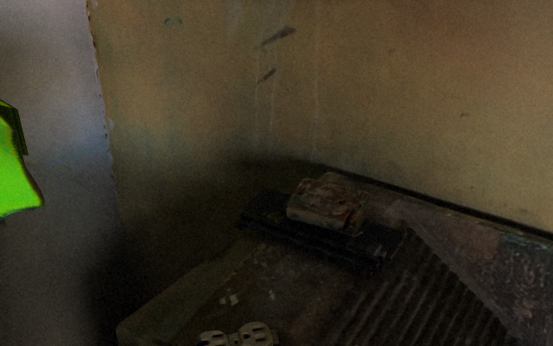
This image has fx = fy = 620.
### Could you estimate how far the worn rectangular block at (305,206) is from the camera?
27.9 inches

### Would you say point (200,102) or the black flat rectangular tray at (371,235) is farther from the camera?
Point (200,102)

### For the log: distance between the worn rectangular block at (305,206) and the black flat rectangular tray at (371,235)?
3.2 inches

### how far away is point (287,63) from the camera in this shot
31.4 inches

